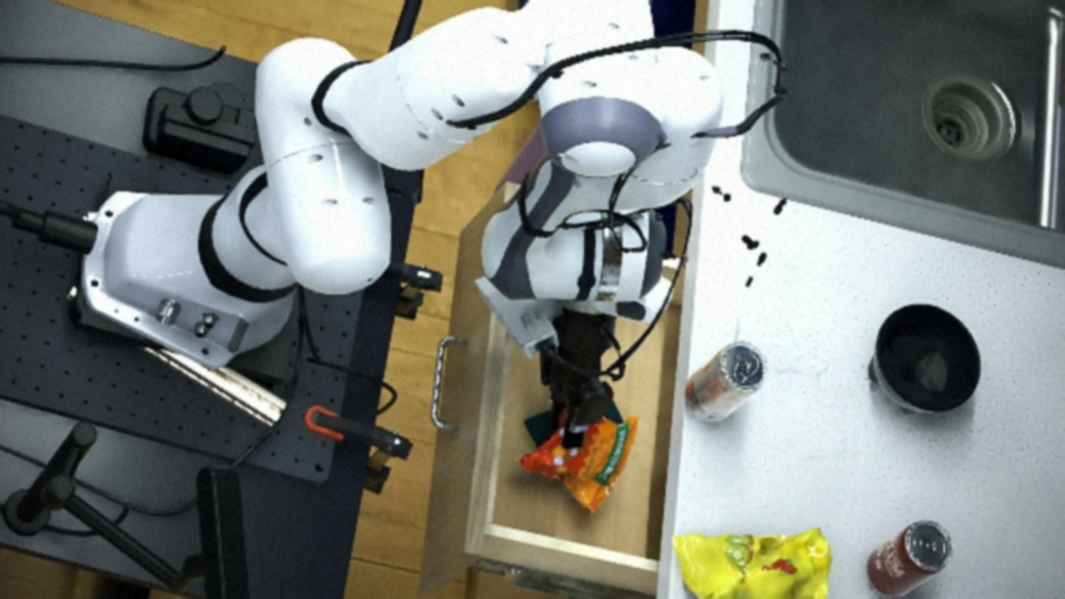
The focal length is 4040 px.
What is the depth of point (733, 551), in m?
4.215
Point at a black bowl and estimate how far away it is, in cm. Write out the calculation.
Position in the image: (937, 353)
Edges: (885, 320), (965, 400)
Size in the image = √((965 - 885)² + (400 - 320)²) = 113 px
Real size ≈ 12.2 cm
Depth = focal length · real size / size in the image = 4040 · 12.2 / 113 = 436.2 cm
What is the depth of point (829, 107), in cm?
464.7
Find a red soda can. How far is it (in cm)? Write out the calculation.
Position in the image: (897, 561)
Edges: (894, 535), (925, 581)
Size in the image = √((925 - 894)² + (581 - 535)²) = 55 px
Real size ≈ 5.7 cm
Depth = focal length · real size / size in the image = 4040 · 5.7 / 55 = 418.7 cm
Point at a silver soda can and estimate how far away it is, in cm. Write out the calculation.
Position in the image: (733, 365)
Edges: (709, 360), (743, 401)
Size in the image = √((743 - 709)² + (401 - 360)²) = 53 px
Real size ≈ 5.7 cm
Depth = focal length · real size / size in the image = 4040 · 5.7 / 53 = 434.5 cm
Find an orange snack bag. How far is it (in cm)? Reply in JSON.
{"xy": [603, 466], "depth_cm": 431.2}
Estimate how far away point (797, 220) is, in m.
4.429
